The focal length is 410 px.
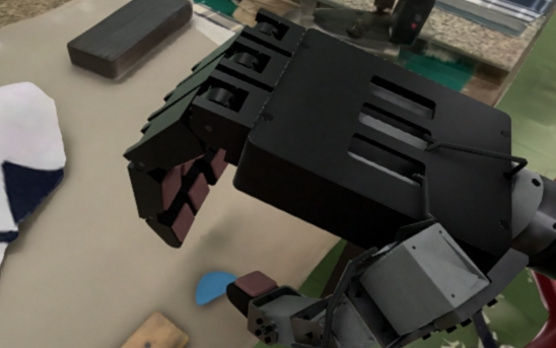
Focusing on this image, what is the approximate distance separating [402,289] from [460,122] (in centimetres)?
11.2

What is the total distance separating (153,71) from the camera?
53.5cm

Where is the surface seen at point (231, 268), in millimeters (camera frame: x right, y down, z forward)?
(-42, 84, 353)

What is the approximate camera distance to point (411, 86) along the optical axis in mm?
249

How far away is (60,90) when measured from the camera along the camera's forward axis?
48.4 centimetres

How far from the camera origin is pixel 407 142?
22.7 centimetres

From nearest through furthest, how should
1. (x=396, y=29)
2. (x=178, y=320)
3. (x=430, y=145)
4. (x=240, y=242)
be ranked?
(x=430, y=145) → (x=178, y=320) → (x=240, y=242) → (x=396, y=29)

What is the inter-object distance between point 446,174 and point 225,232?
0.716ft

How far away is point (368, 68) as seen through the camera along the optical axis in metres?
0.249

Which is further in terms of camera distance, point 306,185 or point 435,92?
point 435,92

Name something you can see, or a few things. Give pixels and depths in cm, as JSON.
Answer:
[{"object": "dark grey block", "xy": [106, 44], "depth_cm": 51.0}]

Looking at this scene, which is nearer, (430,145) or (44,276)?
(430,145)

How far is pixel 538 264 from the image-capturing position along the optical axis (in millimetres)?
230

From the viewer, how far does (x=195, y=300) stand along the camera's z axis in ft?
1.074

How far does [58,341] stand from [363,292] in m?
0.235

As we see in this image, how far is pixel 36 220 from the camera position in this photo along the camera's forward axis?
14.01 inches

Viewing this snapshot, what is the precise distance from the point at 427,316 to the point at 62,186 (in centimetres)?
35.2

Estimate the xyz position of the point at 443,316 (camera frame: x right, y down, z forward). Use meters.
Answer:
(0.063, 0.055, 0.162)
